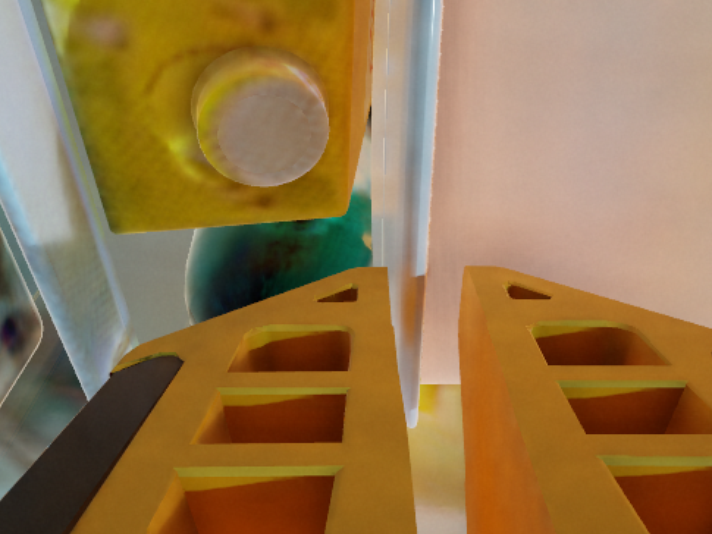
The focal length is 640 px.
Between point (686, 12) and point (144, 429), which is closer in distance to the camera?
point (144, 429)

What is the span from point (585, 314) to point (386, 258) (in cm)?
3.5

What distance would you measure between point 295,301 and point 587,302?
0.106 ft

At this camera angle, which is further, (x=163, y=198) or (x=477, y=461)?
(x=163, y=198)

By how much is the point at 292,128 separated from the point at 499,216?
81 mm

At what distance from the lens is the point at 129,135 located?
0.533 ft

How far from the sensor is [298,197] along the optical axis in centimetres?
18.5

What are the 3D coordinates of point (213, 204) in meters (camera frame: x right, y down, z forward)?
(-0.040, -0.018, 0.182)

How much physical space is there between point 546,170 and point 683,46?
2.2 cm

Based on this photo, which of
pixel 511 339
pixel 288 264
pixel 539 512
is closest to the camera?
pixel 539 512

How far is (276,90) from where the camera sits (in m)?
0.147

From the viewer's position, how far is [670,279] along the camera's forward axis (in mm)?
94

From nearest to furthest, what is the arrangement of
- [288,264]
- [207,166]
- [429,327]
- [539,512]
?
1. [539,512]
2. [429,327]
3. [207,166]
4. [288,264]

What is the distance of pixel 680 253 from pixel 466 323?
34 millimetres

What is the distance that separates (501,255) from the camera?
92 millimetres

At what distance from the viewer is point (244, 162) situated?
0.160 meters

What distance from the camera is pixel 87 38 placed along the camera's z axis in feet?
0.472

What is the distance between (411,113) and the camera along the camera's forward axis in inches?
2.91

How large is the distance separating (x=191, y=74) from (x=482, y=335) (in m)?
0.113

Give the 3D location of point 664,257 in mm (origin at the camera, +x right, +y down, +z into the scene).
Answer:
(45, -1, 91)

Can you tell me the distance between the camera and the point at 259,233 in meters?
0.225

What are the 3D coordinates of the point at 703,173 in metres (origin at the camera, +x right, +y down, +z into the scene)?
(0.046, -0.012, 0.083)

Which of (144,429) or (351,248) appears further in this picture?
(351,248)
